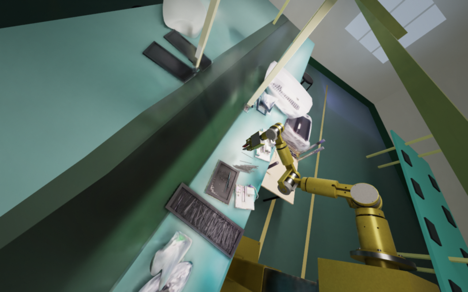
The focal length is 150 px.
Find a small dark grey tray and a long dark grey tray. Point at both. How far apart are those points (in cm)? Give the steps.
Small dark grey tray: pixel (221, 198), depth ≈ 99.9 cm
Long dark grey tray: pixel (182, 184), depth ≈ 92.3 cm
Difference across the image ≈ 24.3 cm
Depth difference = 99.9 - 92.3 = 7.6 cm
Distance = √(difference across the image² + depth difference²) = √(24.3² + 7.6²) = 25.5 cm
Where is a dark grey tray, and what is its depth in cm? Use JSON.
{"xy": [175, 66], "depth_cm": 132.6}
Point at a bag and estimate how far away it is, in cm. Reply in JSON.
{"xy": [183, 242], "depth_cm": 74.6}
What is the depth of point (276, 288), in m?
0.788
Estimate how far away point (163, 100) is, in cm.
113.3
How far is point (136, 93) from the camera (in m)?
1.059
